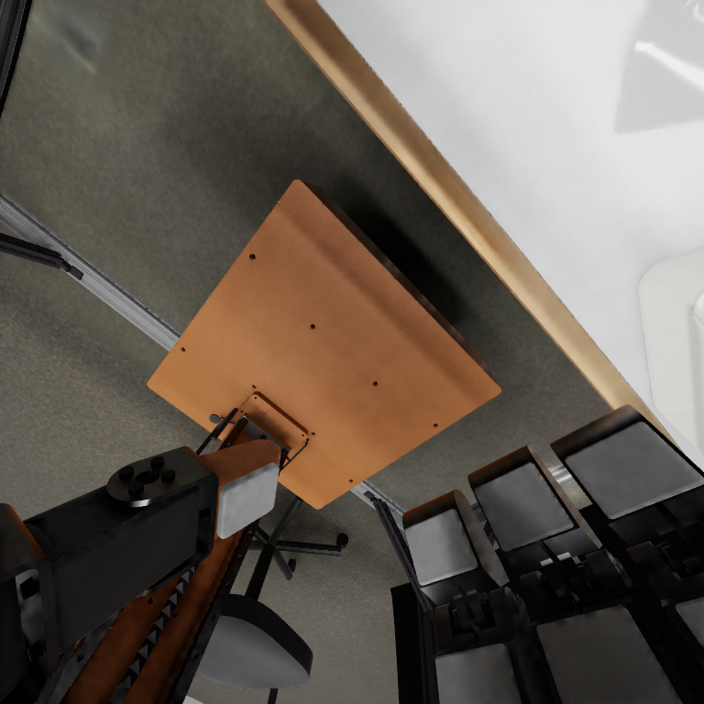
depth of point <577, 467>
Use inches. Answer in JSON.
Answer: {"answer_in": 3.9}
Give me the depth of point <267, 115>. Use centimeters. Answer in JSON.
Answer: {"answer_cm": 72.7}
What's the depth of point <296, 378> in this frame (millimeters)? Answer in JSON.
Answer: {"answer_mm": 679}
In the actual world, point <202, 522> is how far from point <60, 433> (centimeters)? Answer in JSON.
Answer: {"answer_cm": 176.6}
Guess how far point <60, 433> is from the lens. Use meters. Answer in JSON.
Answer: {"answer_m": 1.324}
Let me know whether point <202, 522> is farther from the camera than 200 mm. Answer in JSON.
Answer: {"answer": false}
